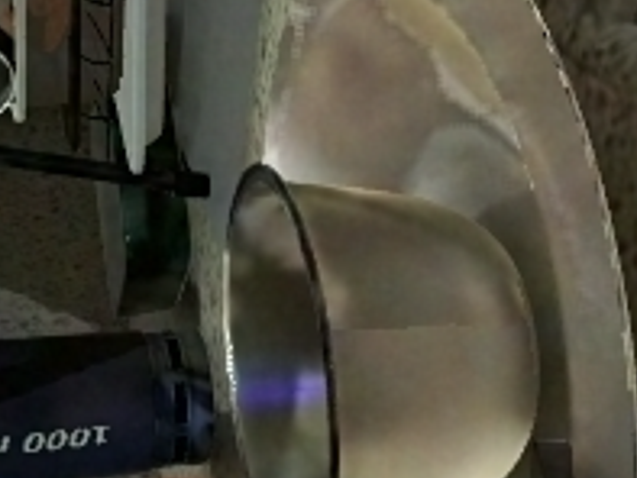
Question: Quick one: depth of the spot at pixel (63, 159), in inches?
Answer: It's 23.3 in away.

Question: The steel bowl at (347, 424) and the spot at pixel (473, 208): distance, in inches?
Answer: Close to 3.2 in.

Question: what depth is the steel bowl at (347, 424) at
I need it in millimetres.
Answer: Looks like 181 mm.

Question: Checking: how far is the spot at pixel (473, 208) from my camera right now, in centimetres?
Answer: It's about 23.8 cm away.

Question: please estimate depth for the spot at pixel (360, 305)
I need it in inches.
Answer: 7.3 in or so.

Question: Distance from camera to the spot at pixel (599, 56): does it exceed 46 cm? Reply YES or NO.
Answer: NO

